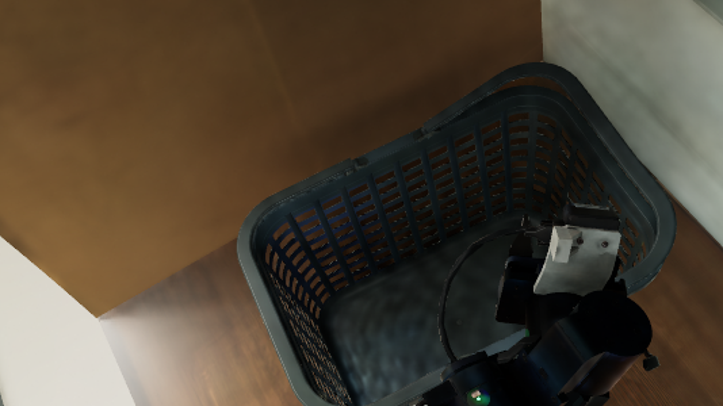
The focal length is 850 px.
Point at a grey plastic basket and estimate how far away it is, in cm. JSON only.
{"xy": [386, 352], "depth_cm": 115.8}
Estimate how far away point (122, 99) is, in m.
1.019
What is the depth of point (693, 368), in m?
1.084
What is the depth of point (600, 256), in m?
0.678
